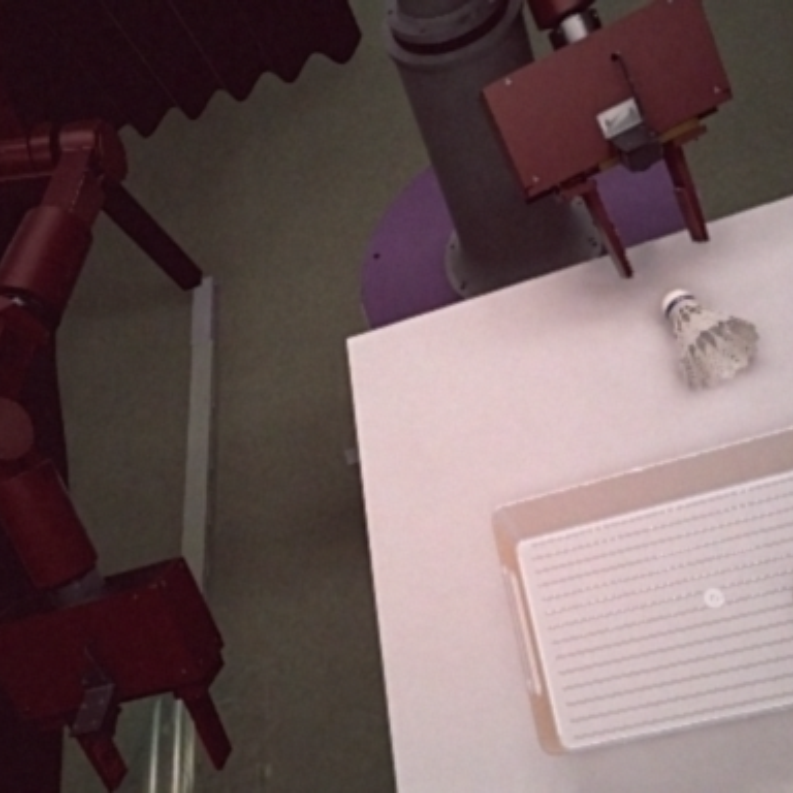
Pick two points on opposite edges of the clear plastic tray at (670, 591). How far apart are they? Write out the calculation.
Real span: about 16.7 cm
Edges: (709, 448), (766, 714)
Span in pixels = sqrt((766 - 709)^2 + (714 - 448)^2) = 272 px
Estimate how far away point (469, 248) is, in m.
1.027
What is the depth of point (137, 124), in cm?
203.8
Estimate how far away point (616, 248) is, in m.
0.534
